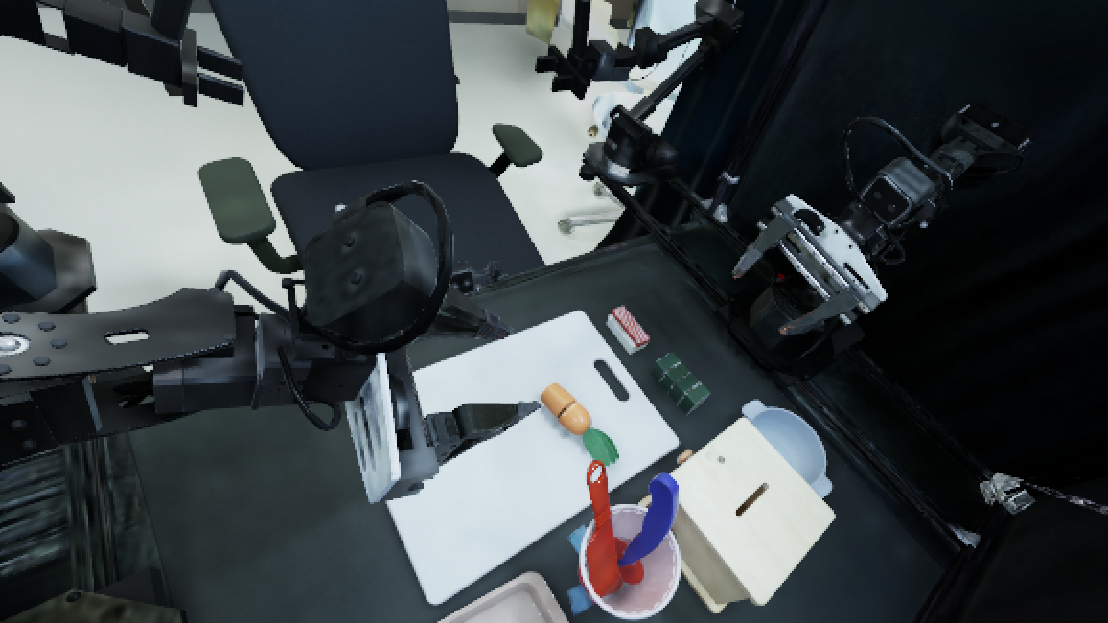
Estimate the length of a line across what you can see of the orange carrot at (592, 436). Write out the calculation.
Actual span ≈ 9.0 cm
Edge pixels: (566, 410), (615, 458)
Span in the image = √((615 - 566)² + (458 - 410)²) = 69 px
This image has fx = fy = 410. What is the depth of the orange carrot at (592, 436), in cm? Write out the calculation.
Depth = focal length · actual span / span in the image = 410 · 9.0 / 69 = 53.5 cm
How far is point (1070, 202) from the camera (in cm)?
54.8
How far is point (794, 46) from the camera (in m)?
0.689
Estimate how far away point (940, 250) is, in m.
0.678
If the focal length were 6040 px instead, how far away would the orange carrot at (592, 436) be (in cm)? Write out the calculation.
Depth = focal length · actual span / span in the image = 6040 · 9.0 / 69 = 787.8 cm
